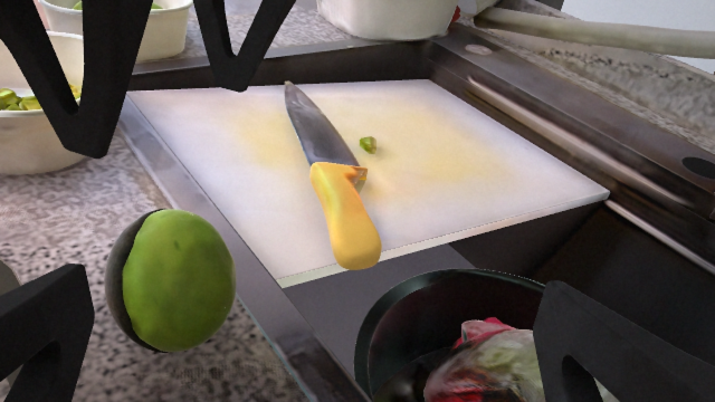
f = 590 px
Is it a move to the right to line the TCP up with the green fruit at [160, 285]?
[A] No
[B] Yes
A

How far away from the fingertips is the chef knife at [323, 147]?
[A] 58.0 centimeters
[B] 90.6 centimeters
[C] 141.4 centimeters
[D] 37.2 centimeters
D

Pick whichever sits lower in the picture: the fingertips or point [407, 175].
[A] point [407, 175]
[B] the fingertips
B

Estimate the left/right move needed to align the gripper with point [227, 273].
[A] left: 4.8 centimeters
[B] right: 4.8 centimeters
A

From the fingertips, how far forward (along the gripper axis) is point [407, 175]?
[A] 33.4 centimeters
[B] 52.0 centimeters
A

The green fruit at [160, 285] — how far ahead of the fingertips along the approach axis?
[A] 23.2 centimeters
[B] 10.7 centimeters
B

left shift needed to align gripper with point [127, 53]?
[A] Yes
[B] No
A

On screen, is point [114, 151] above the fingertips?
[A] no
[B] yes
B

